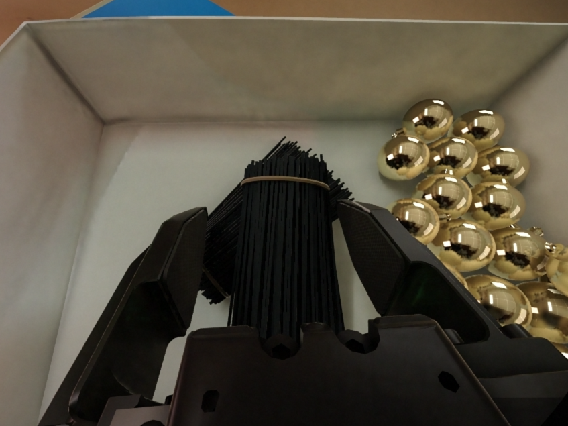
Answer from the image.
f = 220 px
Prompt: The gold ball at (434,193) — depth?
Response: 13.9cm

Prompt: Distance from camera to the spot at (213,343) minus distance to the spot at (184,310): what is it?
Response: -4.0cm

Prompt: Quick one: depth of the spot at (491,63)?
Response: 15.3cm

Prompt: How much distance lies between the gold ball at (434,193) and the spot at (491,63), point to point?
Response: 9.7cm

